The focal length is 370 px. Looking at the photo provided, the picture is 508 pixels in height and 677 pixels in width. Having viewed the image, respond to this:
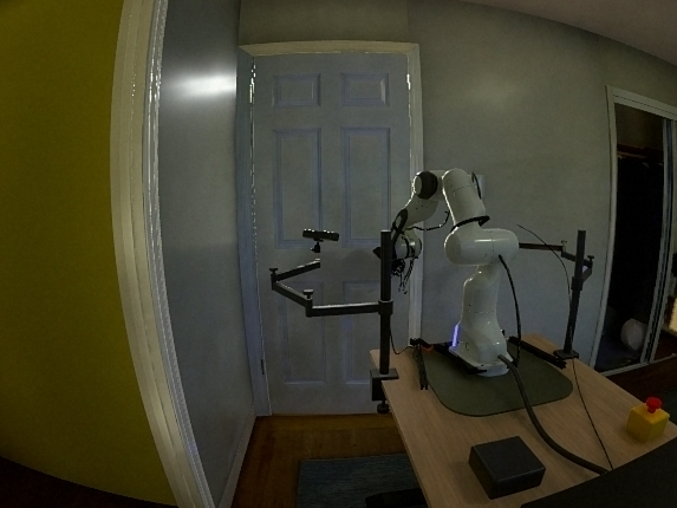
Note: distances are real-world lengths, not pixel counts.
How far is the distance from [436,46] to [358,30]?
16.96 inches

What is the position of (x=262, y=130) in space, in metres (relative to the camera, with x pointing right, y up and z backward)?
(-0.388, 0.630, -1.770)

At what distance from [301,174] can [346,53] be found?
68.1 cm

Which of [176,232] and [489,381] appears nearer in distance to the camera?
[489,381]

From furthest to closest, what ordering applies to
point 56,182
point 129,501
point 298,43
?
1. point 298,43
2. point 129,501
3. point 56,182

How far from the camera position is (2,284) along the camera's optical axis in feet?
3.472

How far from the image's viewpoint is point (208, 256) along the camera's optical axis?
137.0cm

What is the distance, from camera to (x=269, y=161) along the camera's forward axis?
1798 millimetres

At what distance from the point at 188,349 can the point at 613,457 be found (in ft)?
4.028

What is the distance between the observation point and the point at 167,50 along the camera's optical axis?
0.887 meters

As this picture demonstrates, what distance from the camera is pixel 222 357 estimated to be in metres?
1.482

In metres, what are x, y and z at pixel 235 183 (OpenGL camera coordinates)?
(-0.528, 0.360, -1.804)

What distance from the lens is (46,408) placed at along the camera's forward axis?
115.3 centimetres

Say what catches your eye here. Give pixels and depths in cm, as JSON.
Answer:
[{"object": "emergency stop box", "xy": [640, 416], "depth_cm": 57.2}]

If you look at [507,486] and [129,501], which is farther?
[129,501]

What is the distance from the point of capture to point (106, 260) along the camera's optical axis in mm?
1059

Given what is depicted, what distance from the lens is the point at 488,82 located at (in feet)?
5.758

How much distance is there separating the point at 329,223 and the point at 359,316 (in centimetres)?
51.7
